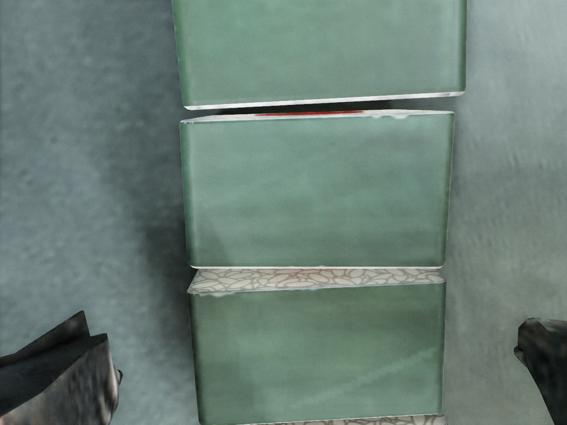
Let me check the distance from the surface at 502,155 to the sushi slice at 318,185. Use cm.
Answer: The distance is about 5.6 cm.
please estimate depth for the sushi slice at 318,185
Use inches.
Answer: Maybe 2.5 in.
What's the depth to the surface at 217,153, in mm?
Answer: The depth is 62 mm.
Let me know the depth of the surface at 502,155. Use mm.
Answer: Close to 99 mm.
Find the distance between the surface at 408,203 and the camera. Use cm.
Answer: Maybe 6.4 cm.
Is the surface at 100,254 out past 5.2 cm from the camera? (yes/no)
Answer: Yes
